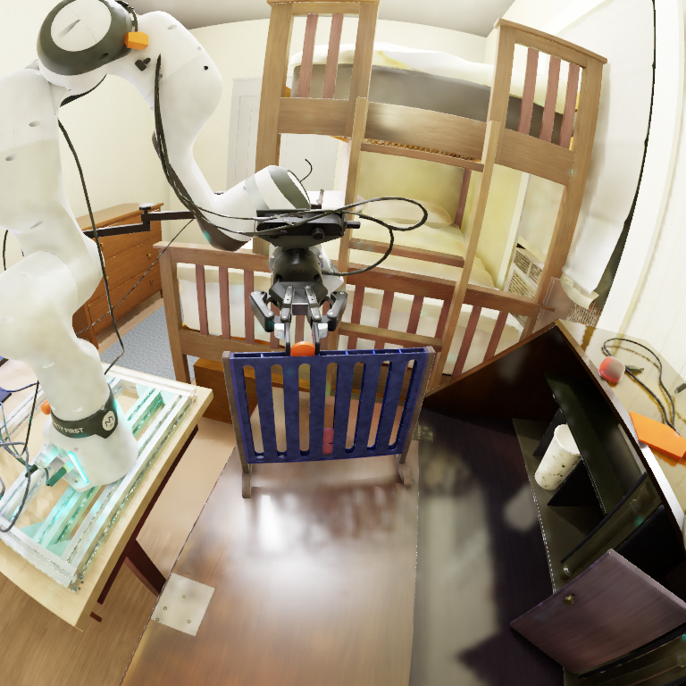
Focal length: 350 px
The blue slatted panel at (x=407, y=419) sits 20.1 inches from the camera.
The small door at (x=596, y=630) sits 8.5 inches from the camera.
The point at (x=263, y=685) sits 10.2 inches from the camera.
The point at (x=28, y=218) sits 10.9 inches from the camera.
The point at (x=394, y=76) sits 36.4 inches from the camera.
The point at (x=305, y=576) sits 15.7 inches from the camera.
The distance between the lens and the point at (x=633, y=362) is 18.8 inches.
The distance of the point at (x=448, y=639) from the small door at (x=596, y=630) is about 7.3 inches.
